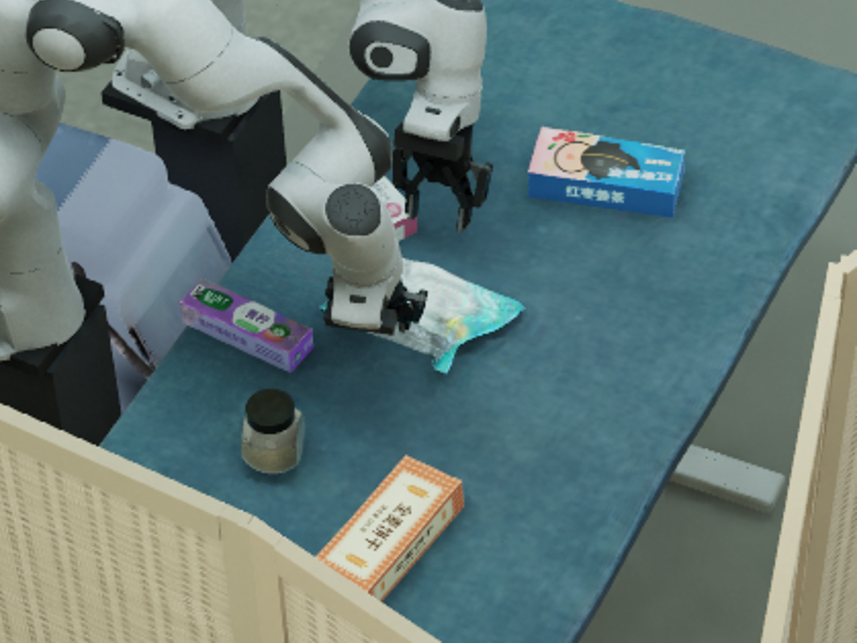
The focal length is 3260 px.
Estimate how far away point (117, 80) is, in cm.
480.2
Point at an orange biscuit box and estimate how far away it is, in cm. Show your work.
Location: (412, 496)
Endpoints: (366, 499), (425, 551)
Size in the image = √((425 − 366)² + (551 − 499)²) = 79 px
Actual size ≈ 10.1 cm
Distance = focal length × actual size / size in the image = 3260 × 10.1 / 79 = 416.8 cm
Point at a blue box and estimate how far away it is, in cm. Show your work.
Location: (604, 160)
Endpoints: (532, 161), (680, 183)
Size in the image = √((680 − 532)² + (183 − 161)²) = 150 px
Actual size ≈ 21.2 cm
Distance = focal length × actual size / size in the image = 3260 × 21.2 / 150 = 460.7 cm
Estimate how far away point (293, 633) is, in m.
3.11
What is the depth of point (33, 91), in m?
4.11
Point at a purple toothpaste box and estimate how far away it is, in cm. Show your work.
Location: (215, 312)
Endpoints: (186, 297), (307, 354)
Size in the image = √((307 − 186)² + (354 − 297)²) = 134 px
Actual size ≈ 19.0 cm
Distance = focal length × actual size / size in the image = 3260 × 19.0 / 134 = 462.2 cm
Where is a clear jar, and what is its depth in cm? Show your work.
Location: (273, 459)
Endpoints: (241, 440), (302, 440)
Size in the image = 302 − 241 = 61 px
Actual size ≈ 8.0 cm
Distance = focal length × actual size / size in the image = 3260 × 8.0 / 61 = 427.5 cm
